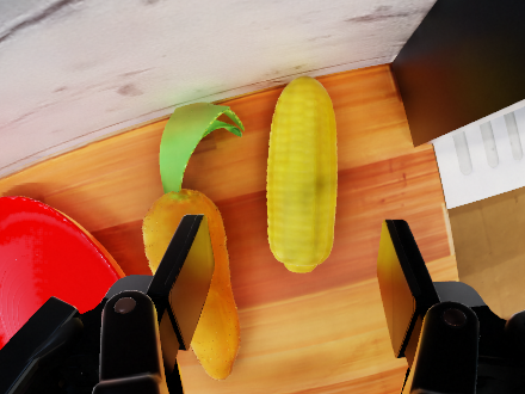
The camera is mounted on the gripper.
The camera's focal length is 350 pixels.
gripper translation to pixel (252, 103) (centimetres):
left: 2, then up: 2, then forward: 9
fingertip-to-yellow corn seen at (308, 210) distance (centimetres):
4
